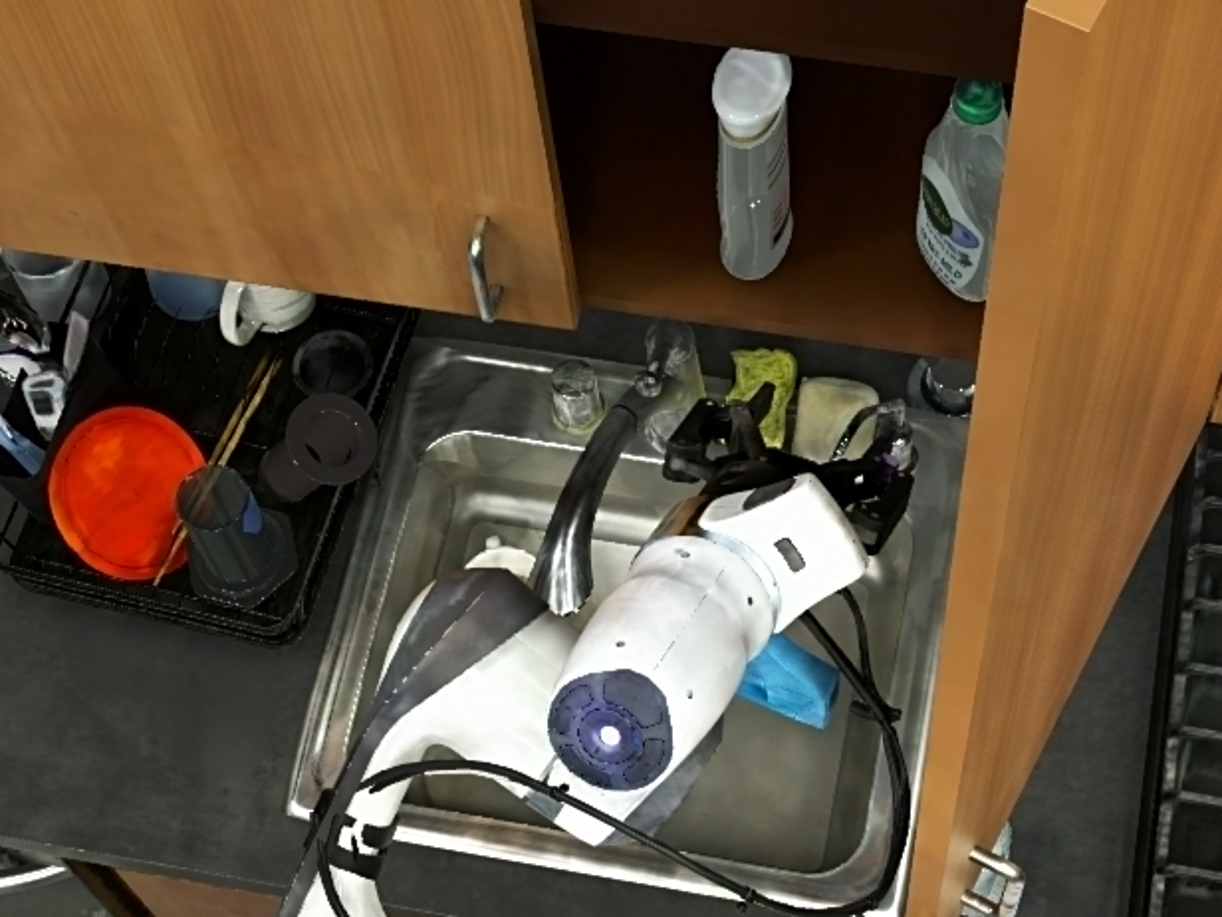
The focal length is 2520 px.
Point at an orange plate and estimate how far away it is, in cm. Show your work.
Position in the image: (98, 505)
Edge pixels: (84, 561), (159, 413)
Apparent size = √((159 - 84)² + (561 - 413)²) = 166 px
Physical size ≈ 15.4 cm
Distance = focal length × physical size / apparent size = 2520 × 15.4 / 166 = 233.8 cm
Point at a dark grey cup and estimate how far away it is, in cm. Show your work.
Position in the image: (243, 532)
Edge pixels: (184, 546), (290, 524)
Apparent size = √((290 - 184)² + (546 - 524)²) = 108 px
Physical size ≈ 9.7 cm
Distance = focal length × physical size / apparent size = 2520 × 9.7 / 108 = 226.3 cm
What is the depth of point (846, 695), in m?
2.368
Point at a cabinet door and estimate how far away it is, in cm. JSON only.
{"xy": [1201, 50], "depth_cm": 89.5}
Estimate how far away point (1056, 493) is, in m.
1.080
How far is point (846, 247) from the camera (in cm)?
183.8
